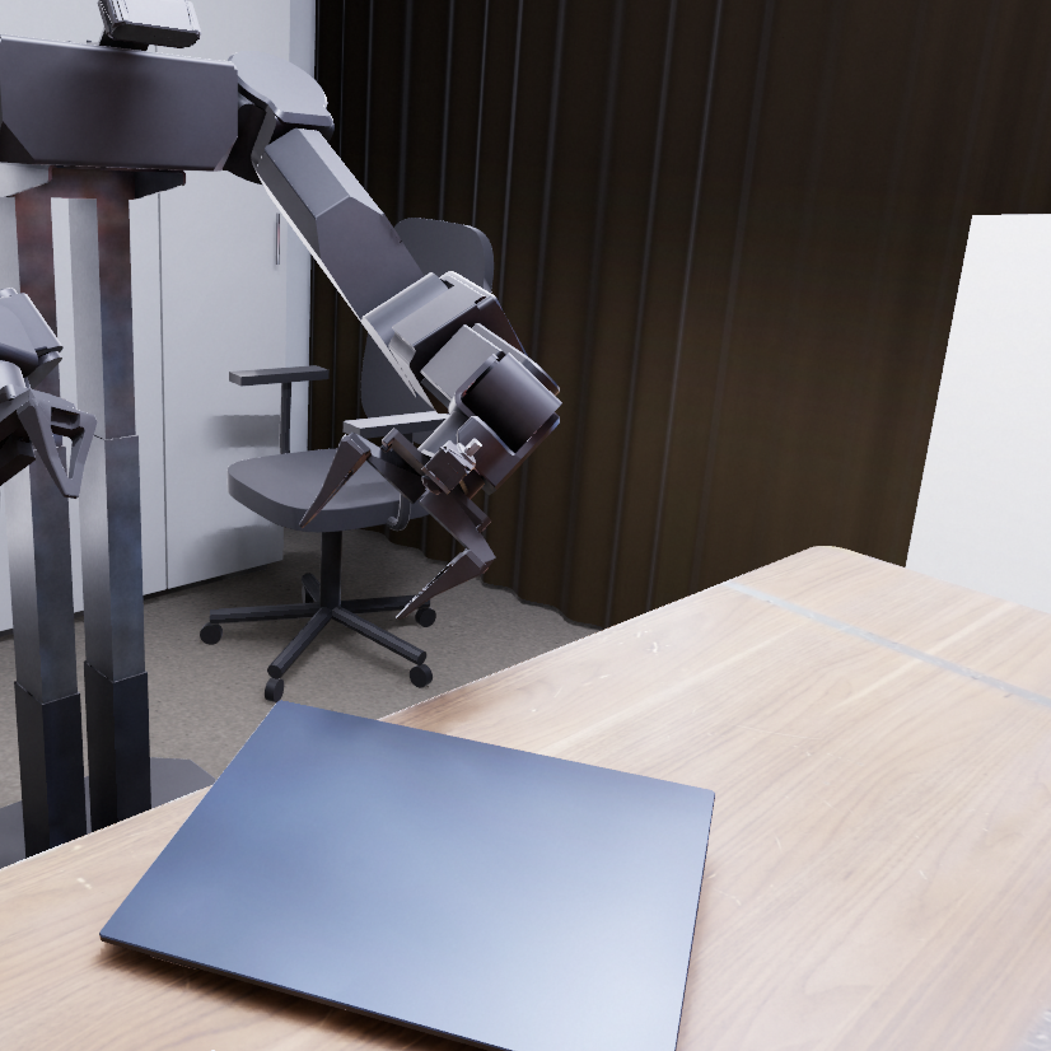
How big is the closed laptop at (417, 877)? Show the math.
True size ≈ 29.7 cm
Edge pixels: (186, 819), (692, 946)
Size in the image = √((692 - 186)² + (946 - 819)²) = 522 px
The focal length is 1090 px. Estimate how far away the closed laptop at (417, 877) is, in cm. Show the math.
Depth = focal length × true size / size in the image = 1090 × 29.7 / 522 = 62.0 cm
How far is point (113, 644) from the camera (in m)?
1.410
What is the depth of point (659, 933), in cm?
57.9
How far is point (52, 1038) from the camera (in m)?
0.523
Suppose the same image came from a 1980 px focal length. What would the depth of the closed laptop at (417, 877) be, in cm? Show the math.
Depth = focal length × true size / size in the image = 1980 × 29.7 / 522 = 112.7 cm
